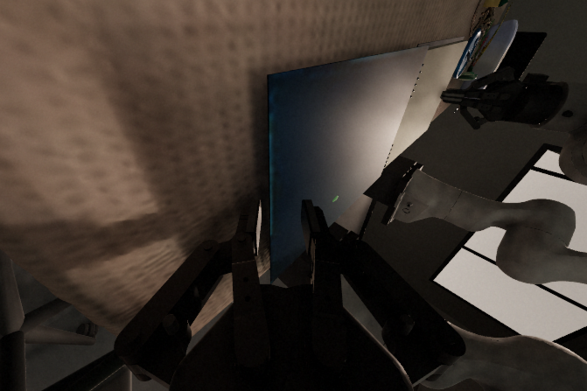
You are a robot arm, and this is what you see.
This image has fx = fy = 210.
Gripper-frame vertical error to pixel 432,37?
For the arm to point straight at pixel 432,37, its up/down shift in gripper coordinates is 128 mm up.

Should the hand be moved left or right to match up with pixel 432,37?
Looks like right.

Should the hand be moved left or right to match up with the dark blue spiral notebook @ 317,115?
Looks like right.

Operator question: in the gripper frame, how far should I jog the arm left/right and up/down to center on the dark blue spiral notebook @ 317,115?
It's 26 mm right and 67 mm up in the gripper's frame.

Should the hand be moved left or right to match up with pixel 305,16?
Looks like right.

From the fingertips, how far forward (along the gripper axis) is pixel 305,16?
About 46 mm.

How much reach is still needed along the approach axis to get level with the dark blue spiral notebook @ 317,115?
Still 32 mm.

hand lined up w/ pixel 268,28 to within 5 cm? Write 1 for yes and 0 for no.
0

